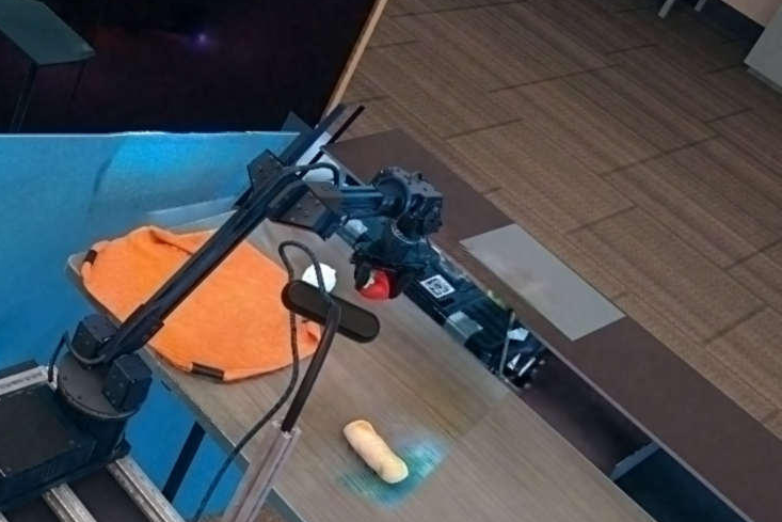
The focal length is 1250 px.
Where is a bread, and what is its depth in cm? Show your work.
Position in the image: (366, 433)
Edge pixels: (350, 423), (400, 480)
Apparent size = √((400 - 350)² + (480 - 423)²) = 76 px
True size ≈ 8.6 cm
Depth = focal length × true size / apparent size = 1250 × 8.6 / 76 = 141.4 cm
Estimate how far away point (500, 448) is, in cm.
156.9
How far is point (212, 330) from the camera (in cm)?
155.3
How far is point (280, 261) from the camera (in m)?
1.735
